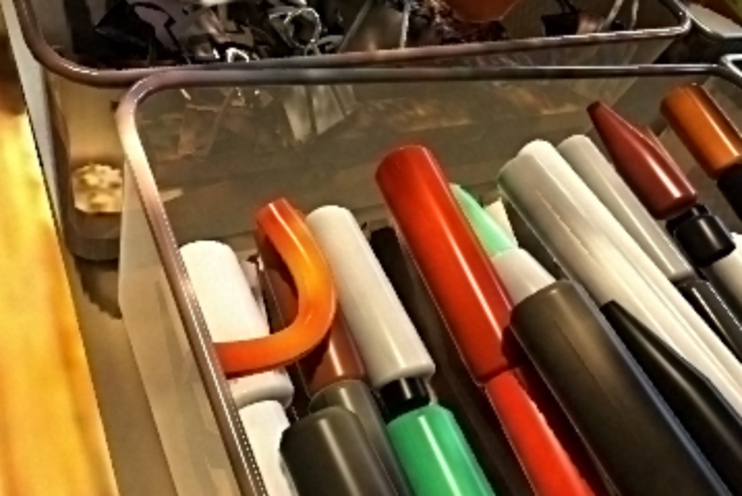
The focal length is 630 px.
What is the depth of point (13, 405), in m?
0.09
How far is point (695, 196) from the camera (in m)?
0.12
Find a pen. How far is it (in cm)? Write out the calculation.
Pixel: (622, 405)
Edge pixels: (611, 484), (685, 431)
Apparent size = sqrt((685 - 611)^2 + (484 - 431)^2) = 91 px
True size: about 1.1 cm
Distance = focal length * true size / apparent size = 630 * 1.1 / 91 = 7.6 cm
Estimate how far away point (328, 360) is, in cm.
9.2
